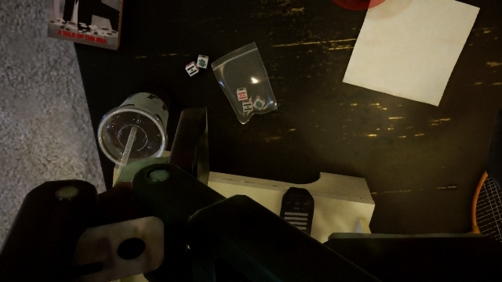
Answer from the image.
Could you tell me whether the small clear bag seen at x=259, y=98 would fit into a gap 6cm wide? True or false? false
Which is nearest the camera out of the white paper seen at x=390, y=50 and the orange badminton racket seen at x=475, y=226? white paper
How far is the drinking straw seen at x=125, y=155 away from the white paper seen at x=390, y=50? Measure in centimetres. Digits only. 43.9
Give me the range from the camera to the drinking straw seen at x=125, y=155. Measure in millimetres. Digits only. 677
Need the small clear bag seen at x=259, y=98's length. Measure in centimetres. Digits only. 10.9
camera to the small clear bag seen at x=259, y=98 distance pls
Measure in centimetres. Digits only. 83.6
